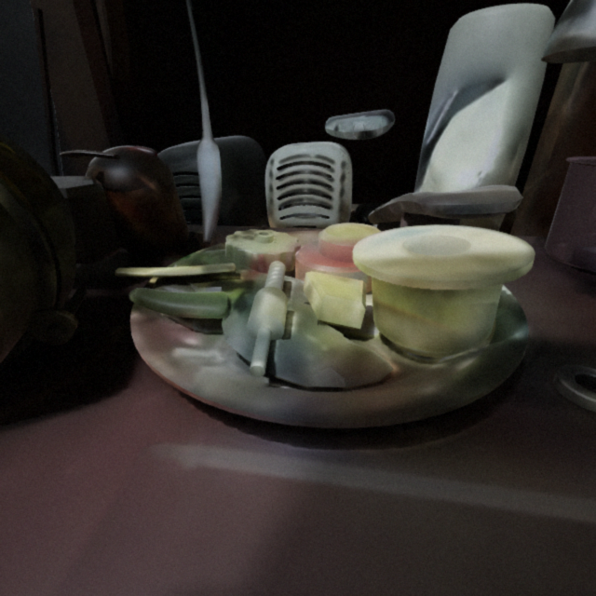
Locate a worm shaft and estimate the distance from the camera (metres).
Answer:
(270, 319), 0.116 metres

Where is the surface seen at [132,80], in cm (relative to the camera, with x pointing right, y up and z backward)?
(-17.1, 22.5, -33.2)

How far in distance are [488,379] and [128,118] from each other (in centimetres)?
39.0

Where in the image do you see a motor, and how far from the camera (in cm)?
(35, 255), 10.4 cm

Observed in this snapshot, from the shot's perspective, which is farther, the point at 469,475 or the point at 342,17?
the point at 342,17

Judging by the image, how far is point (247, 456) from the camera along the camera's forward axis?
0.09 meters

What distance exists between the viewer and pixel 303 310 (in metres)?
0.14

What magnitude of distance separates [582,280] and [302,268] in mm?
171

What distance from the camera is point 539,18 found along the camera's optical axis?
0.27 meters

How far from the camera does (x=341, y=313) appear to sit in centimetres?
13.1

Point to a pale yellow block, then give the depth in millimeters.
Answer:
(332, 298), 130 millimeters

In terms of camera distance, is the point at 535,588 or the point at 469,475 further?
the point at 469,475

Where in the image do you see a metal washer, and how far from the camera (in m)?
(576, 376), 0.116 m

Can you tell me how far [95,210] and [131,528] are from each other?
6.02 inches

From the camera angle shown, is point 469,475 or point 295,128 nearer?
point 469,475

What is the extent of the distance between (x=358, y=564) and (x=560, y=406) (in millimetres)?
87

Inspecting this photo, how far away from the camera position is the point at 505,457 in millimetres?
92

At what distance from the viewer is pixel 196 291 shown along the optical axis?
155mm

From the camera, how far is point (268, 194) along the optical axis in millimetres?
373

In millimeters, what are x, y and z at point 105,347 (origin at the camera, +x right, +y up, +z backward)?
(-84, -22, -140)

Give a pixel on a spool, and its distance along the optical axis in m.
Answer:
(450, 275), 0.098 m

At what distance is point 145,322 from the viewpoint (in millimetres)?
129
